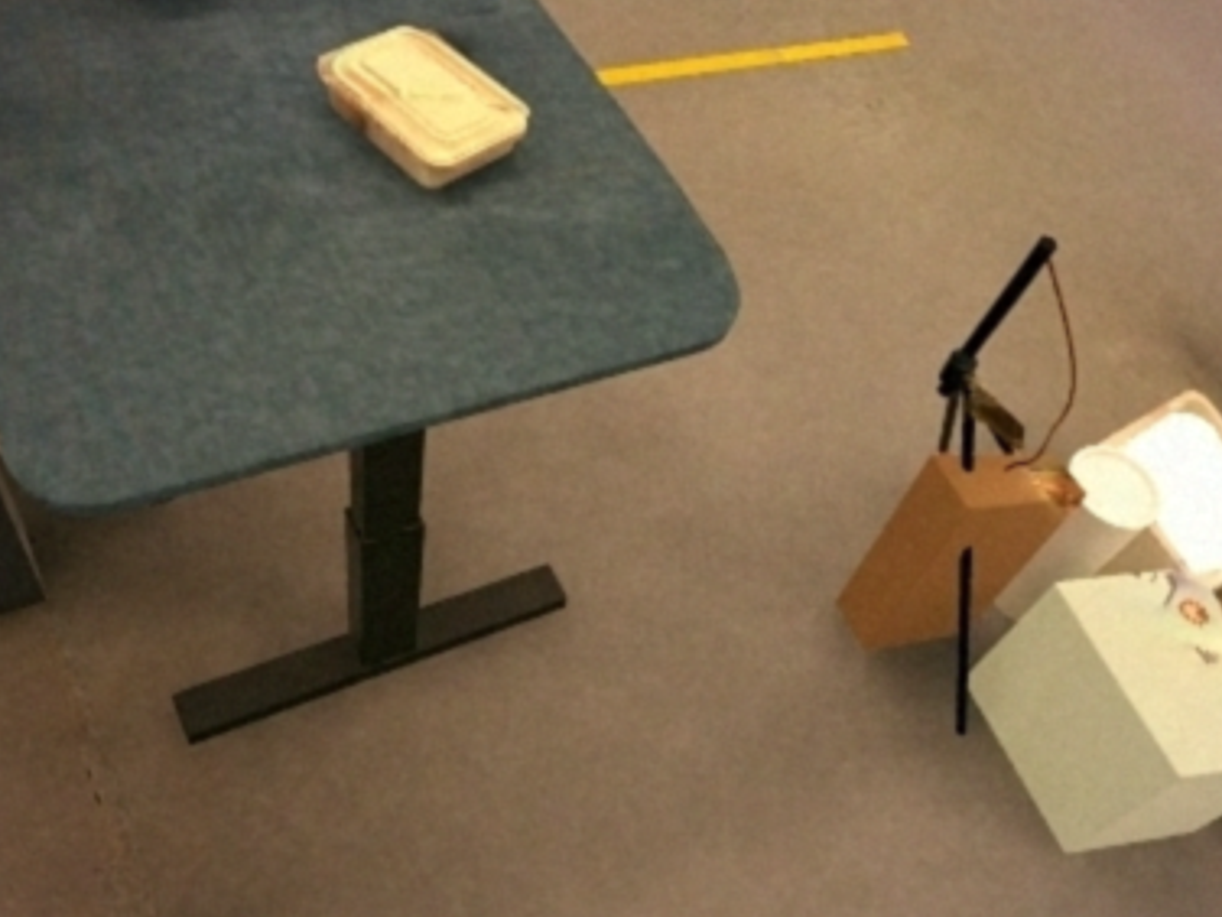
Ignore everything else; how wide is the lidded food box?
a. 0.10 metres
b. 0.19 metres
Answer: b
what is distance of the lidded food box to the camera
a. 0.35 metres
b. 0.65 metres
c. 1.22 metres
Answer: c
